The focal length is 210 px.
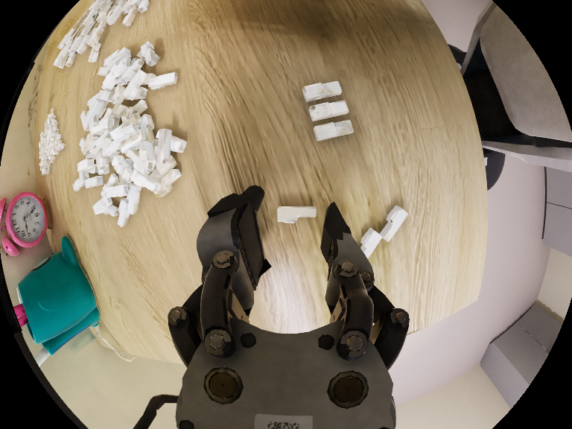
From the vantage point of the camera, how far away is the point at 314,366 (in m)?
0.052

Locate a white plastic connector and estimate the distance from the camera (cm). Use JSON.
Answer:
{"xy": [345, 129], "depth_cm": 12.5}

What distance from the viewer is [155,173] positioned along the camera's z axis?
0.138 metres

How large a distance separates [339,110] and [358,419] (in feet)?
0.514

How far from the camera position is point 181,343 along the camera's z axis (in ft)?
0.199

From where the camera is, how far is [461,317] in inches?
38.42

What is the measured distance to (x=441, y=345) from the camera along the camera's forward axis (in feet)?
3.392

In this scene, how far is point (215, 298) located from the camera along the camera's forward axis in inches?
2.50

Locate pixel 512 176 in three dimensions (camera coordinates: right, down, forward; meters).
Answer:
(1.520, -0.253, 0.752)

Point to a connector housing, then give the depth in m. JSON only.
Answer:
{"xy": [129, 73], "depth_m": 0.108}

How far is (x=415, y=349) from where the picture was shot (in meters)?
1.040

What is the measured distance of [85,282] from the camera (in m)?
0.171

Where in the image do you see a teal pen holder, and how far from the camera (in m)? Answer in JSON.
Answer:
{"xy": [76, 303], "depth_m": 0.146}

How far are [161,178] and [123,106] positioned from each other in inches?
2.95

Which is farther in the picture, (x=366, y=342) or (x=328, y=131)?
(x=328, y=131)

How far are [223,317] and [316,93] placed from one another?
0.436 ft

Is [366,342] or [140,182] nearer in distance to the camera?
[366,342]

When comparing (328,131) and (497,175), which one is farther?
(497,175)

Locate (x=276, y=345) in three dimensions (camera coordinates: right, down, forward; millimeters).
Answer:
(-3, 43, 57)

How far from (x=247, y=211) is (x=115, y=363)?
456 mm
